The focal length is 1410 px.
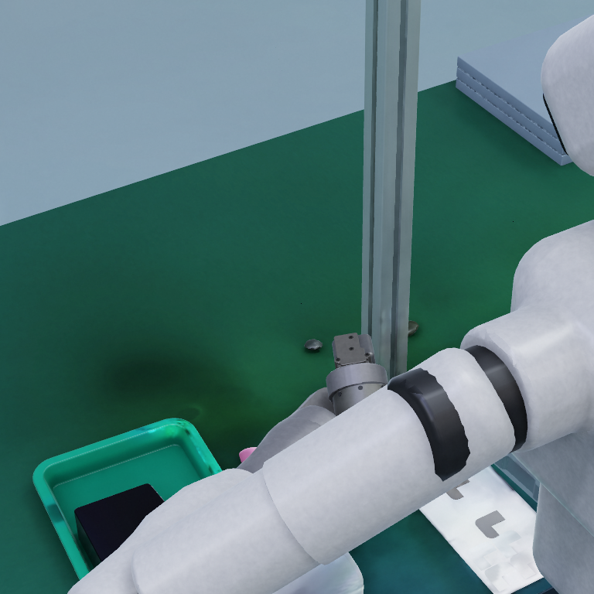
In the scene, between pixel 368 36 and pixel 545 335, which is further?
pixel 368 36

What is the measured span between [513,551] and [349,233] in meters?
0.641

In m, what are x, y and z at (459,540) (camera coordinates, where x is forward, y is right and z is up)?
(1.602, 0.184, -0.276)

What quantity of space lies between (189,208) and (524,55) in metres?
0.645

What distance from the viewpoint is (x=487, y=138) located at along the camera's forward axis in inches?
89.55

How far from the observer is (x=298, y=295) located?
196.3 cm

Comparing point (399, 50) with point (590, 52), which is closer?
point (590, 52)

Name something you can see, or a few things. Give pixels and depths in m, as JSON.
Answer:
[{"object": "grey metal post", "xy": [385, 209], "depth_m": 1.567}]

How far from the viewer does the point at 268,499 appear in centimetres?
102.7

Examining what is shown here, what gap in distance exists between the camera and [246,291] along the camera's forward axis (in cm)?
197.3

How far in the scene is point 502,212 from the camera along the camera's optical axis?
6.927 feet

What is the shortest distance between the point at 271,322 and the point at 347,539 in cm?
90.8

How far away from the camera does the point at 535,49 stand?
237.5 cm

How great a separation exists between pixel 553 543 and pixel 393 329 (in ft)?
1.623

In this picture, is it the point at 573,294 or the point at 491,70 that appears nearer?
the point at 573,294

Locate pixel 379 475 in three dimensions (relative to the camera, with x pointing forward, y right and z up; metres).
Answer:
(1.003, 0.059, -0.127)

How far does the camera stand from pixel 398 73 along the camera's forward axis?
1.468 metres

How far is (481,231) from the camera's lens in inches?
81.64
